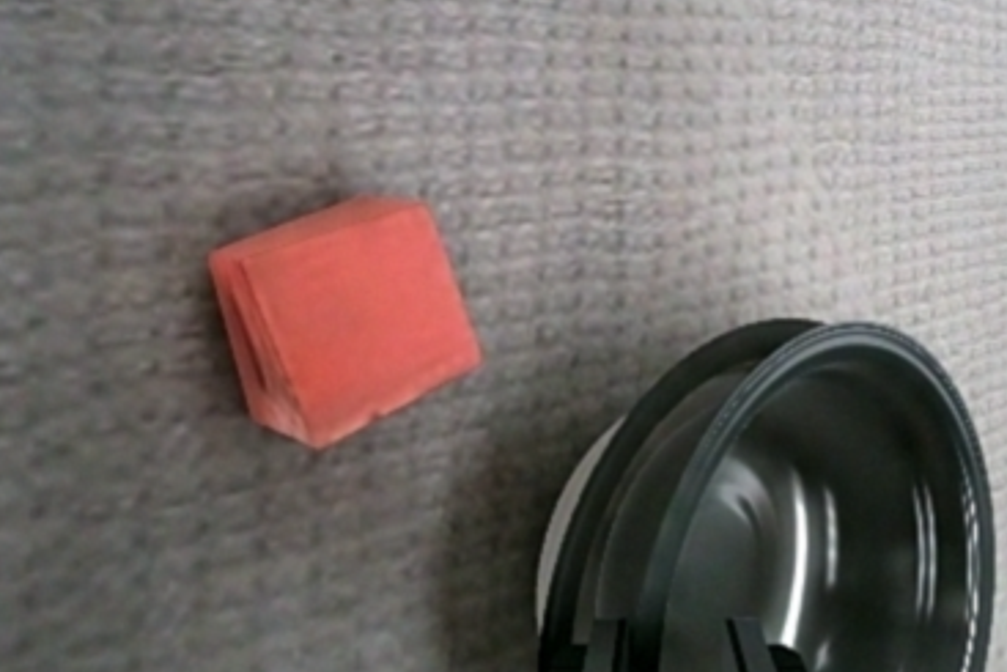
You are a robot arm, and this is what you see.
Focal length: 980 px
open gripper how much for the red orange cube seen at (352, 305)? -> Around 4.6 centimetres.
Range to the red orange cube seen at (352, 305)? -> Around 17.5 centimetres.
